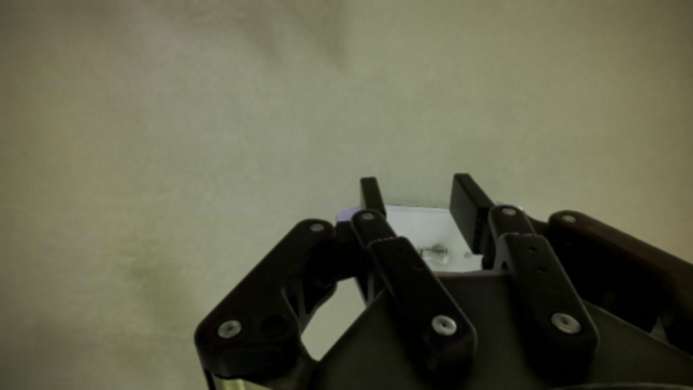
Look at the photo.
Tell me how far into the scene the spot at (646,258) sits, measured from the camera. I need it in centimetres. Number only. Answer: 9.8
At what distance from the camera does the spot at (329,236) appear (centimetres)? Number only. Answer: 11.6
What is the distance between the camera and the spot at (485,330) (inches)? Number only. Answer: 3.2
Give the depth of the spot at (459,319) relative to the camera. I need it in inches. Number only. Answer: 2.9
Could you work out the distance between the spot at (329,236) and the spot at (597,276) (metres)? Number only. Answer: 0.091
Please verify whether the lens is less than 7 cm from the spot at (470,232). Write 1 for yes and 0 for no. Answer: 0
